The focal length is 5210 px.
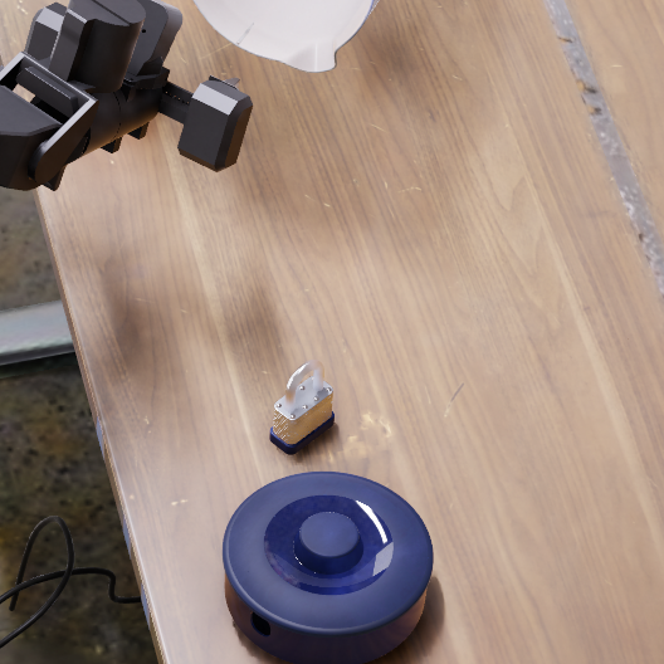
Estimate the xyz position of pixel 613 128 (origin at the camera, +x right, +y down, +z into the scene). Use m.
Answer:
(0.230, -0.166, 4.257)

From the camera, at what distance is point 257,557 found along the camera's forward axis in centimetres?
387.3

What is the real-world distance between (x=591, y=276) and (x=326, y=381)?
0.796 feet

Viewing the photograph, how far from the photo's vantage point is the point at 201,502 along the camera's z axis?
3975mm

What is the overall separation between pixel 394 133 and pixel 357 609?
54.0cm

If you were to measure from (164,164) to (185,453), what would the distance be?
1.006 ft

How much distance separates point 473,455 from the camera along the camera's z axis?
13.182 ft

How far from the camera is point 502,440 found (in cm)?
402.9

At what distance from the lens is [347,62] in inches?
169.10

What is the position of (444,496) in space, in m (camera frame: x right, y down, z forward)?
(0.086, 0.126, 3.990)

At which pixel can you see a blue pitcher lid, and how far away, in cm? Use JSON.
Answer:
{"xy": [323, 572], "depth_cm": 386.8}

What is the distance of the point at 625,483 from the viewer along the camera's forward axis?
400.6cm

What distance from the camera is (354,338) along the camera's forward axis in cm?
409.3

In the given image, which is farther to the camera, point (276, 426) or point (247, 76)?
point (247, 76)

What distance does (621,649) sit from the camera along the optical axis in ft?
12.79

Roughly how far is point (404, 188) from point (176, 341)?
24.9 centimetres

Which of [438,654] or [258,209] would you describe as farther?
[258,209]
